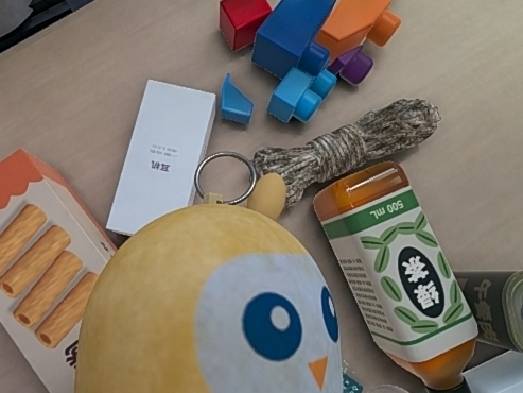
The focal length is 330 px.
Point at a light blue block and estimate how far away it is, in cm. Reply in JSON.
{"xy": [294, 90], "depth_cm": 28.3}
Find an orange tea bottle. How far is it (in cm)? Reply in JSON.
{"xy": [397, 270], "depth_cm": 23.8}
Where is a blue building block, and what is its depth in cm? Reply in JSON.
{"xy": [296, 26], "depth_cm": 28.1}
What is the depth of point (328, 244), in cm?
30.0
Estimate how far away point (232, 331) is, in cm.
8.9
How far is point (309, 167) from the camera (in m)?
0.280
